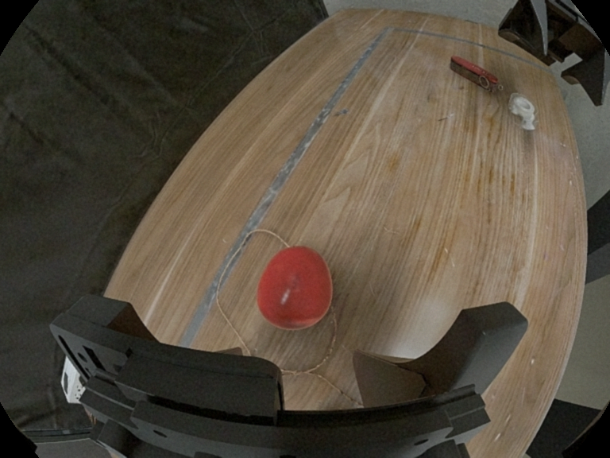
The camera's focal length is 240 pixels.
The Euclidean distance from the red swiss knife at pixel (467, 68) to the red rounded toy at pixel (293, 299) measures 19.7 inches.
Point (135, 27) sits 9.3 inches from the camera.
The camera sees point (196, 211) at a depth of 14.9 inches.
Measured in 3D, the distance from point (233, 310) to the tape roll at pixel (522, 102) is 23.1 inches.
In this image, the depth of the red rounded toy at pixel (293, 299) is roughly 8.0 inches.
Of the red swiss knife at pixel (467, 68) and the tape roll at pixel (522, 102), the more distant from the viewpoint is the red swiss knife.
